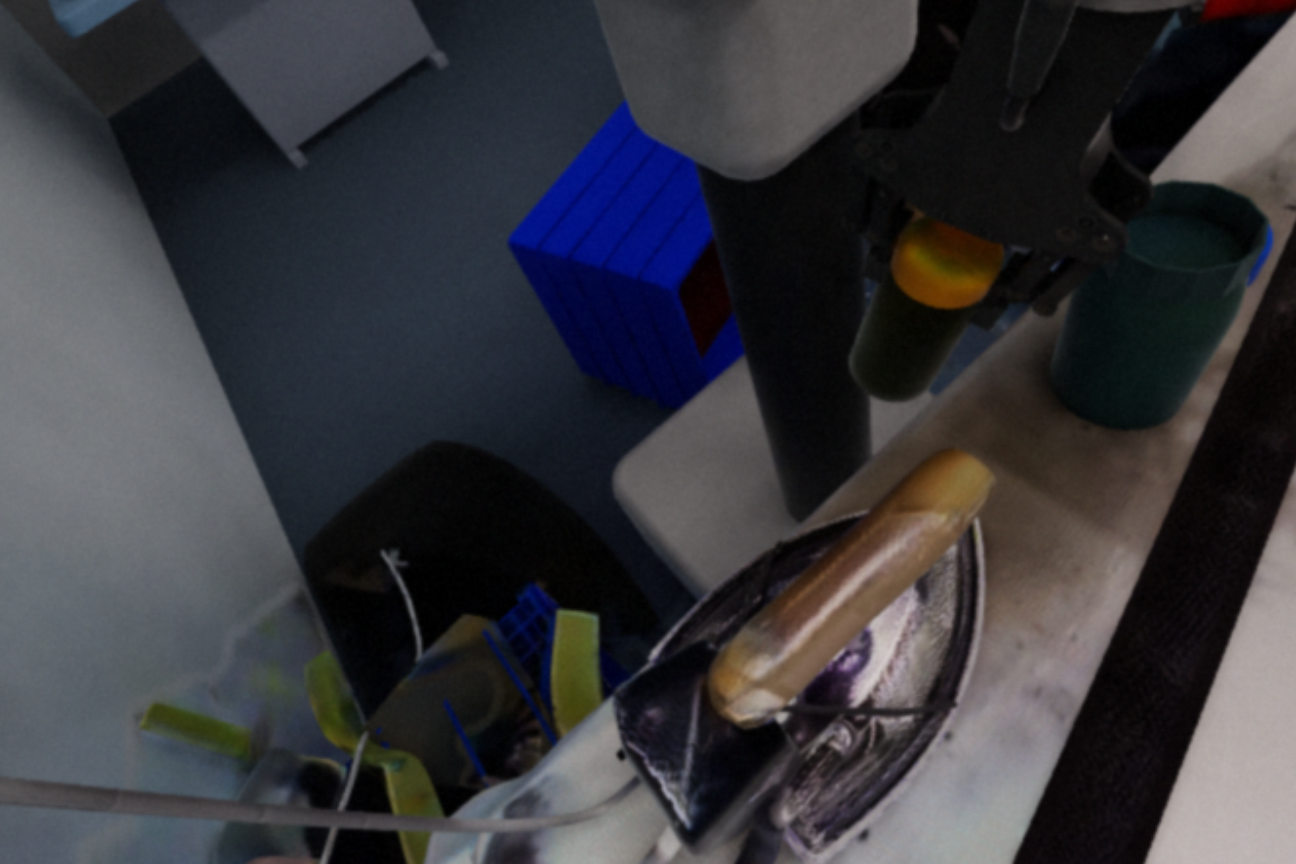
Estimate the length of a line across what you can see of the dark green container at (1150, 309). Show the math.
Real size: about 15.7 cm
Opposite edges: (1085, 419), (1224, 187)
Size in the image = sqrt((1224 - 1085)^2 + (419 - 187)^2) = 270 px
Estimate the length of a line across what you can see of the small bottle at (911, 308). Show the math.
Real size: about 3.9 cm
Opposite edges: (874, 290), (963, 333)
Size in the image = sqrt((963 - 874)^2 + (333 - 290)^2) = 99 px
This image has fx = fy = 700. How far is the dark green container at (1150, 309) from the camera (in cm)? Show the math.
Distance = focal length * real size / size in the image = 700 * 15.7 / 270 = 40.7 cm
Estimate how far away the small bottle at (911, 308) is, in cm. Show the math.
Distance = focal length * real size / size in the image = 700 * 3.9 / 99 = 27.6 cm
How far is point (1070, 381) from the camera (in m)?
0.458
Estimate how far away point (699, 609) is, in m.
0.474
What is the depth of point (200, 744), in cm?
85.2
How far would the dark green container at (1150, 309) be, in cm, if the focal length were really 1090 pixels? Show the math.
Distance = focal length * real size / size in the image = 1090 * 15.7 / 270 = 63.4 cm
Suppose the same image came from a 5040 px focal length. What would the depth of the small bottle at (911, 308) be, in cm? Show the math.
Distance = focal length * real size / size in the image = 5040 * 3.9 / 99 = 198.5 cm
